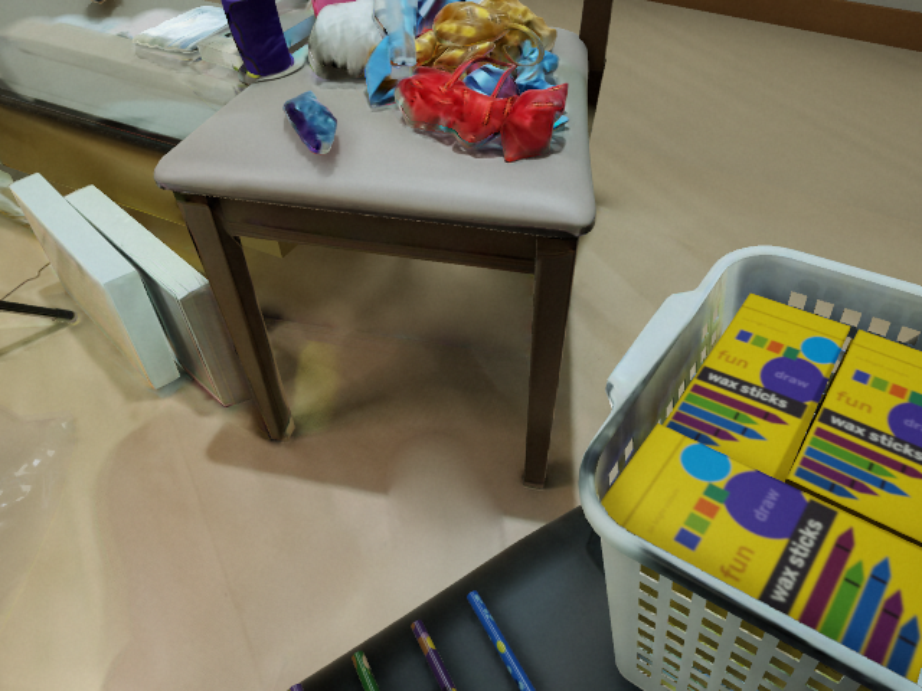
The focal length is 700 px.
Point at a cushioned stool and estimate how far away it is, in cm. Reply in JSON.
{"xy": [546, 206], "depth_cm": 61.7}
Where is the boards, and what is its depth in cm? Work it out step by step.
Pixel: (65, 235)
Opposite edges: (12, 182), (175, 364)
Apparent span = sqrt((175 - 12)**2 + (364 - 182)**2) = 244 px
True span ~ 36.5 cm
Distance from the camera = focal length * true span / apparent span = 700 * 36.5 / 244 = 104.7 cm
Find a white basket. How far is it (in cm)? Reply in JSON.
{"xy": [793, 269], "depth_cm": 34.5}
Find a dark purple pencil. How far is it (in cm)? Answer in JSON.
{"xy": [434, 664], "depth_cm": 36.5}
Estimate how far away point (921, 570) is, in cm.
23.3
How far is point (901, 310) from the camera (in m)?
0.322
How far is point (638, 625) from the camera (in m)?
0.293
